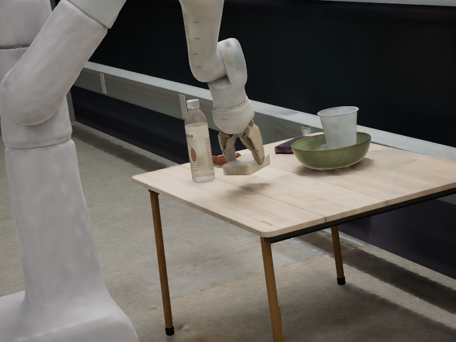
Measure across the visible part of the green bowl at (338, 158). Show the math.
Physical span ≈ 18.4 cm
Opposite edges: (293, 153), (368, 149)
Apparent span = sqrt((368 - 293)^2 + (153 - 149)^2) = 75 px
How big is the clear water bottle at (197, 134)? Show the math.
Physical span ≈ 19.0 cm
Opposite edges: (193, 107), (204, 182)
Apparent span = sqrt((204 - 193)^2 + (182 - 107)^2) = 76 px
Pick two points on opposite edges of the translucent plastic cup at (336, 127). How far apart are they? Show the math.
Physical span ≈ 8.4 cm
Opposite edges: (323, 130), (356, 123)
Apparent span = sqrt((356 - 323)^2 + (130 - 123)^2) = 34 px
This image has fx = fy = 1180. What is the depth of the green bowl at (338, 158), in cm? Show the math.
Distance from the camera = focal length * physical span / apparent span = 1180 * 18.4 / 75 = 289.5 cm
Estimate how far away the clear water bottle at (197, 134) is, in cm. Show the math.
Distance from the camera = focal length * physical span / apparent span = 1180 * 19.0 / 76 = 295.0 cm
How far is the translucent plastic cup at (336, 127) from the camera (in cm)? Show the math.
Distance from the camera = focal length * physical span / apparent span = 1180 * 8.4 / 34 = 291.5 cm
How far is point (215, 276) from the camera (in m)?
3.679
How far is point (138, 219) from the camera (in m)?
4.505
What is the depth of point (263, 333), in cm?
314.3
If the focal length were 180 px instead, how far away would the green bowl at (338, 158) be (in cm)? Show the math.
Distance from the camera = focal length * physical span / apparent span = 180 * 18.4 / 75 = 44.2 cm
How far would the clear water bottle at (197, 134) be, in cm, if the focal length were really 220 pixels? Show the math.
Distance from the camera = focal length * physical span / apparent span = 220 * 19.0 / 76 = 55.0 cm
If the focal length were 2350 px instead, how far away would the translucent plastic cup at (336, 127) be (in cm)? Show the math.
Distance from the camera = focal length * physical span / apparent span = 2350 * 8.4 / 34 = 580.6 cm
